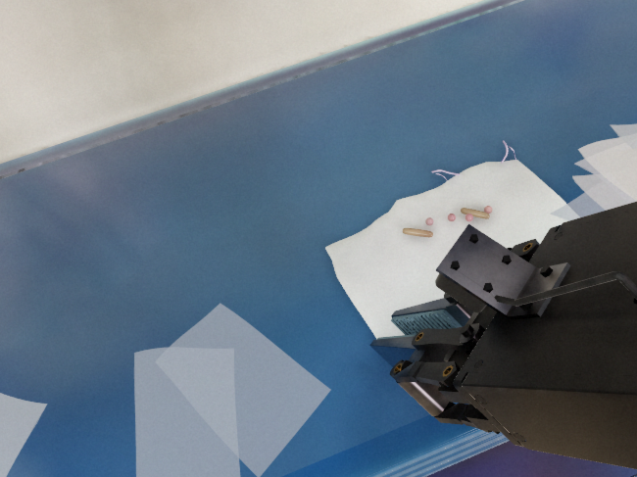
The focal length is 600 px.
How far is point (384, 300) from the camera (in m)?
0.423
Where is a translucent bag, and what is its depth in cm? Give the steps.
Location: (204, 433)
Edge pixels: (135, 435), (236, 433)
Size in pixels = √((236 − 135)² + (435 − 433)²) = 101 px
Actual size ≈ 6.7 cm
Depth = focal length × actual size ÷ size in pixels = 600 × 6.7 ÷ 101 = 39.8 cm
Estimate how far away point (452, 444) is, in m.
0.363
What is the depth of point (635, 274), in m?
0.201
